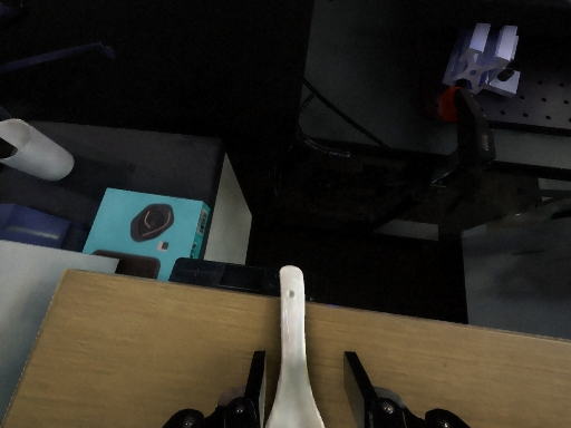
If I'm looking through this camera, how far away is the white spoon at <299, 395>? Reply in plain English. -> Seen from the camera, the white spoon at <299, 395> lies at a depth of 148 mm.
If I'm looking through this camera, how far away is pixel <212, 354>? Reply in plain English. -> Seen from the camera, pixel <212, 354> lies at a depth of 157 mm.
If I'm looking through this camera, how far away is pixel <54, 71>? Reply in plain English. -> Seen from the camera, pixel <54, 71> lies at a depth of 1209 mm.
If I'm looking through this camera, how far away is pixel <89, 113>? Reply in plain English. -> Seen from the camera, pixel <89, 113> lies at a depth of 1138 mm.
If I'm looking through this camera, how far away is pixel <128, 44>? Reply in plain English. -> Seen from the camera, pixel <128, 44> lies at a depth of 1269 mm.
